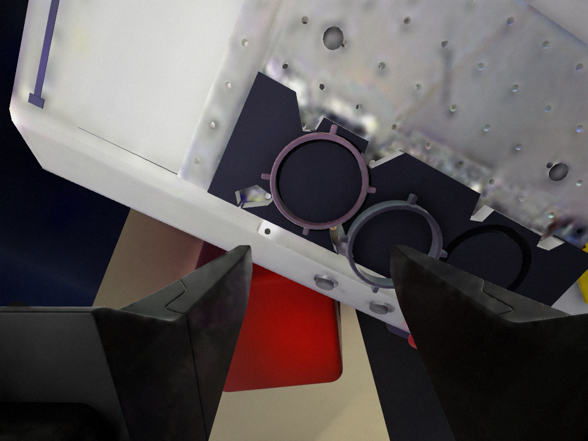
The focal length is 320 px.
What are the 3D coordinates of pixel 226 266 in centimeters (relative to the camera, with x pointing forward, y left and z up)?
(8.8, 1.9, -1.3)

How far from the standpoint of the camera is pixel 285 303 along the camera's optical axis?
0.57 metres

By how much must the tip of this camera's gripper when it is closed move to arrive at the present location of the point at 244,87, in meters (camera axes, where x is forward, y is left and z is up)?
(0.031, 0.032, 0.074)

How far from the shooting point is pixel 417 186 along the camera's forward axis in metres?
0.15

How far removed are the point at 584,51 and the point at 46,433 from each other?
20.9 centimetres

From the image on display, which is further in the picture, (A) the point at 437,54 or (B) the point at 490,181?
(B) the point at 490,181

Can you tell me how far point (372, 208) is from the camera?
151mm

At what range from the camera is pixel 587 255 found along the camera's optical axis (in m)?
0.16

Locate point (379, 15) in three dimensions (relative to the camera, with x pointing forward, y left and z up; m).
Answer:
(0.132, -0.036, 0.086)

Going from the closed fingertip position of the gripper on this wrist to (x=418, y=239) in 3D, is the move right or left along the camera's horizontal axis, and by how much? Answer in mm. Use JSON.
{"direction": "right", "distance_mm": 53}

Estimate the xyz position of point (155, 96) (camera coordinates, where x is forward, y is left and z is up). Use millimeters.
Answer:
(189, 83, 74)

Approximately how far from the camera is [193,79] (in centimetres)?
18.6

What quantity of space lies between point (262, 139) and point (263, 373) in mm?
594

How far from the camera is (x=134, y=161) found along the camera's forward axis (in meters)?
0.20

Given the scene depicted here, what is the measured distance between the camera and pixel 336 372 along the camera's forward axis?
2.045 ft

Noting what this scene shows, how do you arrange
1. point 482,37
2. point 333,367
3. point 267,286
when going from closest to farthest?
point 482,37
point 267,286
point 333,367

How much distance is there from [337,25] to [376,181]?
6.9 centimetres

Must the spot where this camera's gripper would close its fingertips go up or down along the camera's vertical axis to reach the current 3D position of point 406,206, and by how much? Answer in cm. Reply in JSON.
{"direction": "up", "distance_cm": 2.0}

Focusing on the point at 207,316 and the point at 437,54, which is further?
the point at 437,54

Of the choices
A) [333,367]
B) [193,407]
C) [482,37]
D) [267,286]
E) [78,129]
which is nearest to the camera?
[193,407]

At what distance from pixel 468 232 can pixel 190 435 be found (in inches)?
6.05

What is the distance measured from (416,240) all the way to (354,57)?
0.301ft

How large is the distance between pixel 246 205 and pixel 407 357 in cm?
45.9

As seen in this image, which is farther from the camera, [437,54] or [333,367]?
[333,367]

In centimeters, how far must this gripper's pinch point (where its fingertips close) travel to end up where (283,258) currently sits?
13.6

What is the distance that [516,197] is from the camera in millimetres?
160

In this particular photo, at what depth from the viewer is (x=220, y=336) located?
0.08 m
